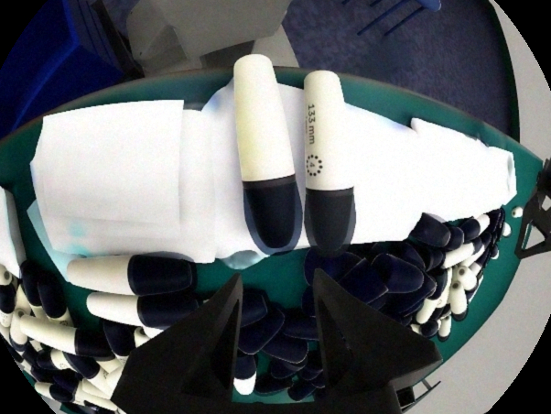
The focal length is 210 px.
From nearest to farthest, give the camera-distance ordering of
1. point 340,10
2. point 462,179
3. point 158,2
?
point 158,2 < point 462,179 < point 340,10

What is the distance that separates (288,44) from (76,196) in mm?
734

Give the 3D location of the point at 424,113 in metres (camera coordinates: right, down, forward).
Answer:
(0.179, -0.111, 0.187)

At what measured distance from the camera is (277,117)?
0.394ft

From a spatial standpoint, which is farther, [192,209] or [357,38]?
[357,38]

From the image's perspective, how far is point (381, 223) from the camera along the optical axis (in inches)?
7.62

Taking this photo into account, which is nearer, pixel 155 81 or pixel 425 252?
pixel 155 81

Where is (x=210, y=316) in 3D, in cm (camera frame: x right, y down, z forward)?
(-2.2, 3.8, 6.3)

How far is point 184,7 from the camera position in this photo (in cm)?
13.4

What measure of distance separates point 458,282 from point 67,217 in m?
0.541

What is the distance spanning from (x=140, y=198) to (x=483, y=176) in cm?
46.9

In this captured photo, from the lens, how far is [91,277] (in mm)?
123

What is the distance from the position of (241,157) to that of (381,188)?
136mm

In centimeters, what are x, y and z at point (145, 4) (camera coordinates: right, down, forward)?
(-36.1, -56.5, 29.2)

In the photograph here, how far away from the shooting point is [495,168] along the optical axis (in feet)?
0.807

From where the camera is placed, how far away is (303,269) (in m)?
0.204

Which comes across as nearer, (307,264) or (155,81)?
(155,81)

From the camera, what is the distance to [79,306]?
0.159m

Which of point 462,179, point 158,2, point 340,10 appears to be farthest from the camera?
point 340,10

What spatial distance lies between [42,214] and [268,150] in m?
0.237

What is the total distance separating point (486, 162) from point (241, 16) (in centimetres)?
46.2

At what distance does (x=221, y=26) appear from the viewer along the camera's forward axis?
0.667 ft

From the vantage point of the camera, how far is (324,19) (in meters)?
0.749
